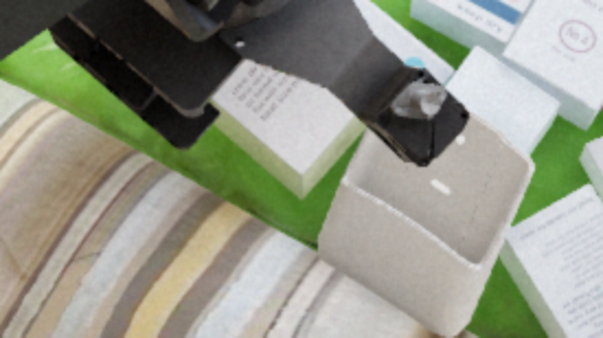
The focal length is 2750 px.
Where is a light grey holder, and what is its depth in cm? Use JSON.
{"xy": [444, 257], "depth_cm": 102.6}
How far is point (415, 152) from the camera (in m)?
0.942
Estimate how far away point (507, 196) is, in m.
1.027
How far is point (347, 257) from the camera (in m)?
1.054
